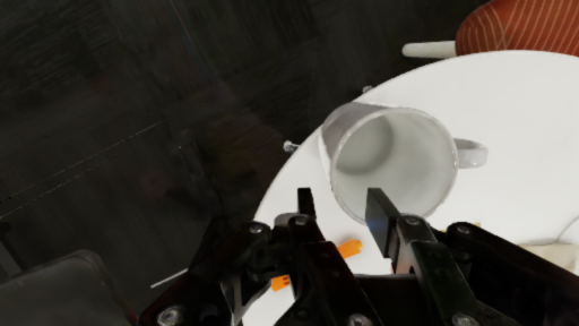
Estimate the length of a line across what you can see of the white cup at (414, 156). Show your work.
Actual size ≈ 12.6 cm
Edges: (324, 168), (487, 147)
Apparent size = sqrt((487 - 324)^2 + (168 - 147)^2) = 164 px
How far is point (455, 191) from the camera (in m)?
0.35
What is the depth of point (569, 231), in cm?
35.8
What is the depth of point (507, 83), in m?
0.31
